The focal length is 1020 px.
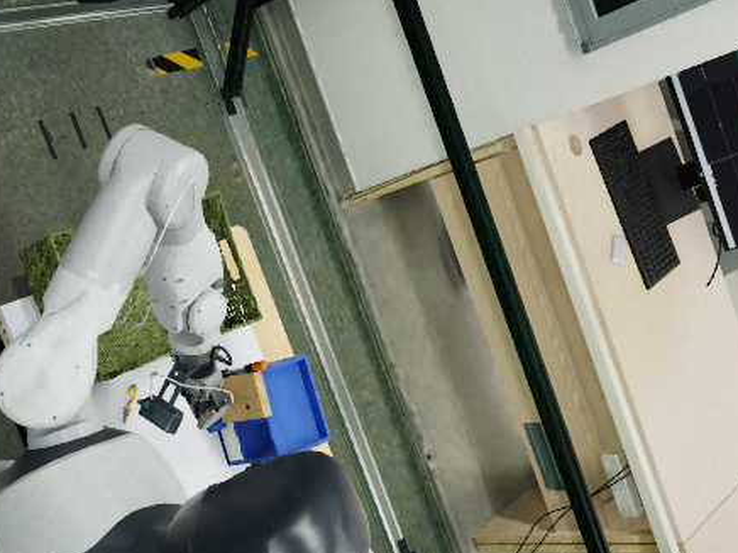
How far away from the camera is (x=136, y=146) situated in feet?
4.049

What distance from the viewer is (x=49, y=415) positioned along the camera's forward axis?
1.193 metres

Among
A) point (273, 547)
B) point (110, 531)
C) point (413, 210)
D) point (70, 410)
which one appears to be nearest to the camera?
point (273, 547)

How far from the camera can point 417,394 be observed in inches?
129.05

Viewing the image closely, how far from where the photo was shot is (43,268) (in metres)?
1.686

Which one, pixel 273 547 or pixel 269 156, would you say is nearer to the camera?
pixel 273 547

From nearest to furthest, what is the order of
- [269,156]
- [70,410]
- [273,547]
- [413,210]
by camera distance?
[273,547] < [70,410] < [269,156] < [413,210]

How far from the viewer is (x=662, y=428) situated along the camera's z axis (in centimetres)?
284.0

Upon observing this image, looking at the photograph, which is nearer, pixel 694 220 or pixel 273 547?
pixel 273 547

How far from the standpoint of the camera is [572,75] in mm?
2599

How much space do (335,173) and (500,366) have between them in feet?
2.569

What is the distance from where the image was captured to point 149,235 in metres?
1.241

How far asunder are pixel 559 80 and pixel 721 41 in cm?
41.4

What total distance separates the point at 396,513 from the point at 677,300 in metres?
1.046

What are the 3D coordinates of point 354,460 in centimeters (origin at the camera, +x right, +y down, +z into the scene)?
(-4.3, 55.0, 301.9)

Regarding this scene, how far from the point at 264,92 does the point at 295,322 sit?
70.4 centimetres

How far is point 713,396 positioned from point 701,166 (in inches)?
26.55

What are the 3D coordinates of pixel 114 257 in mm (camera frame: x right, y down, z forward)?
(-307, -23, 1212)

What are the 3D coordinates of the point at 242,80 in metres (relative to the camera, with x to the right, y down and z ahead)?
(-0.375, -0.582, 3.030)

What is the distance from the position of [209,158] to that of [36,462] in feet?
5.873

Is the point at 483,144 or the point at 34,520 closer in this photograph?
the point at 34,520

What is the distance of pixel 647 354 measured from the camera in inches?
112.60

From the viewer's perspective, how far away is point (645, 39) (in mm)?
2456
